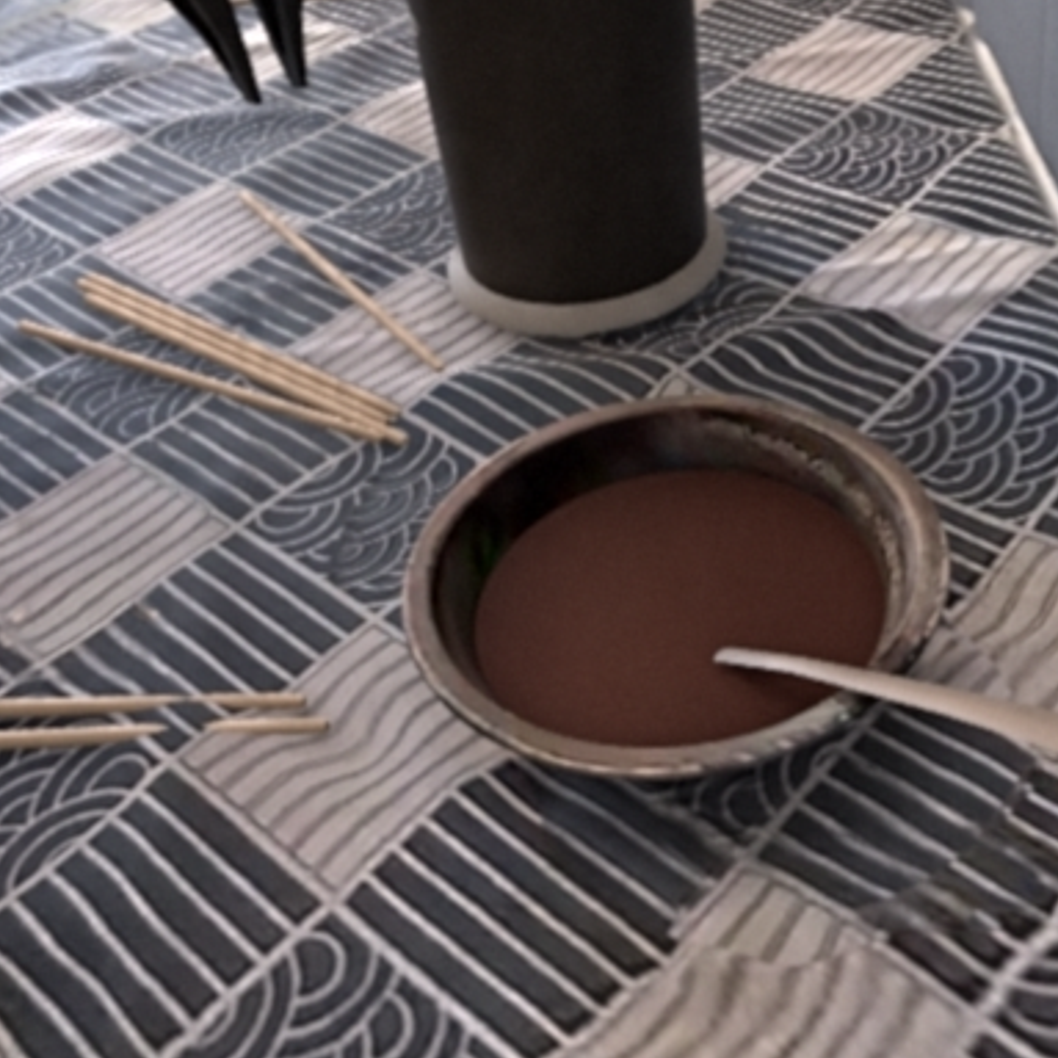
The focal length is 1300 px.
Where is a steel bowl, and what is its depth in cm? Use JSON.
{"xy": [730, 520], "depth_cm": 40.6}
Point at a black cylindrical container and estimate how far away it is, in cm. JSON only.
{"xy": [622, 216], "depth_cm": 50.1}
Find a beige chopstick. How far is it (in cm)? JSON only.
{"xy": [241, 393], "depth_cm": 50.8}
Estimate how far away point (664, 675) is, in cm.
36.2
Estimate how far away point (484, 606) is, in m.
0.387
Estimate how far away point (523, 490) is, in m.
0.408
